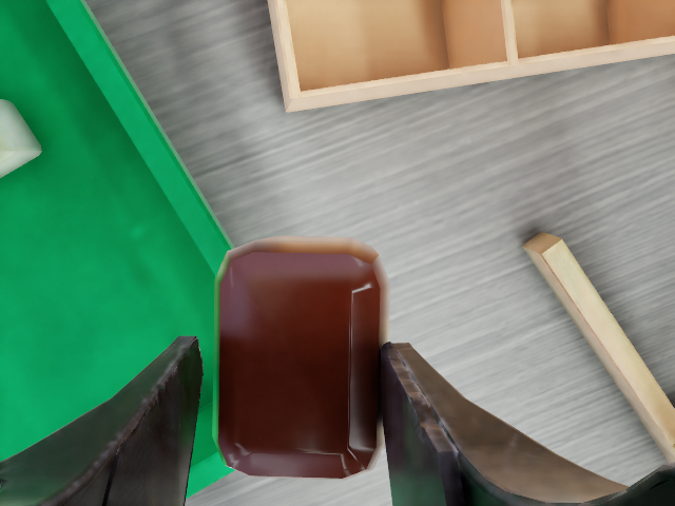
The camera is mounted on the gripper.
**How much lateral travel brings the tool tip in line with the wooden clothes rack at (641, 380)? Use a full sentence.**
Seen from the wrist camera, the wooden clothes rack at (641, 380) is offset from the fingertips by 160 millimetres right.

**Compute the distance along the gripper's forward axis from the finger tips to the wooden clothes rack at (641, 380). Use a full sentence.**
Ignoring sideways offset, the wooden clothes rack at (641, 380) is ahead of the fingertips along the tool axis by 94 millimetres.

